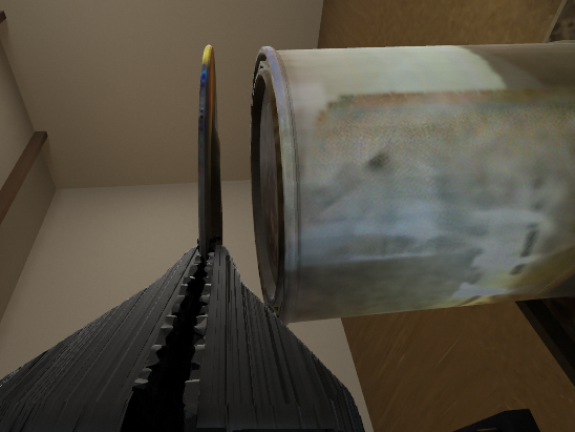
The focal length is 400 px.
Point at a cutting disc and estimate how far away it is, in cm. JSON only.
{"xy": [213, 150], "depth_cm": 13.7}
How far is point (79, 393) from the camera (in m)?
0.050
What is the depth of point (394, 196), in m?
0.114
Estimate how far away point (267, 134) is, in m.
0.170
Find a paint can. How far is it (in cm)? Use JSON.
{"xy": [547, 123], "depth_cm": 12.2}
